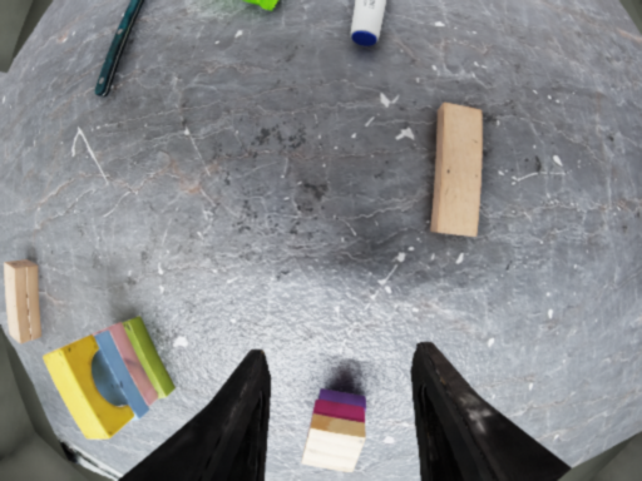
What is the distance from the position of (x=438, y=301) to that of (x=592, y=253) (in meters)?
0.131

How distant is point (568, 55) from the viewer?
154 mm

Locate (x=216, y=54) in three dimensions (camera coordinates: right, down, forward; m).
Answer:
(-0.072, -0.128, 0.176)

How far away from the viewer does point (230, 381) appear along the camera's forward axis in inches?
3.07

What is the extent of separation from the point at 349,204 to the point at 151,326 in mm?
161

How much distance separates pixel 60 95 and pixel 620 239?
0.497 metres

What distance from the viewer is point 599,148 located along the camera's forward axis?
15.7cm

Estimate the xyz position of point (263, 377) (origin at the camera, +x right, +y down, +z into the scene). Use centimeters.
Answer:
(-1.9, 4.7, 9.6)

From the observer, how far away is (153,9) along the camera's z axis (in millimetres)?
178

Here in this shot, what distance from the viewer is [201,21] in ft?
0.575

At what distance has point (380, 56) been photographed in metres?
0.168

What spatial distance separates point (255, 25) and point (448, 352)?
10.01 inches

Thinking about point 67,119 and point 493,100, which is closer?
point 493,100

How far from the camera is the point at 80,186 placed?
0.191 meters

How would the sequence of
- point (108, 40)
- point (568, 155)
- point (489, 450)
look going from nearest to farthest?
point (489, 450)
point (568, 155)
point (108, 40)

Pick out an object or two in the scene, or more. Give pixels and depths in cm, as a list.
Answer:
- purple wood block (344, 397): 17.4 cm
- yellow wood block (72, 382): 11.7 cm
- magenta wood cube (359, 411): 15.9 cm
- lime green wood block (138, 325): 18.4 cm
- natural wood block (452, 213): 15.6 cm
- pink wood block (136, 368): 16.9 cm

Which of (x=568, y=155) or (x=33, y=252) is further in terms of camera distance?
(x=33, y=252)

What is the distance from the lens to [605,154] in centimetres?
15.6
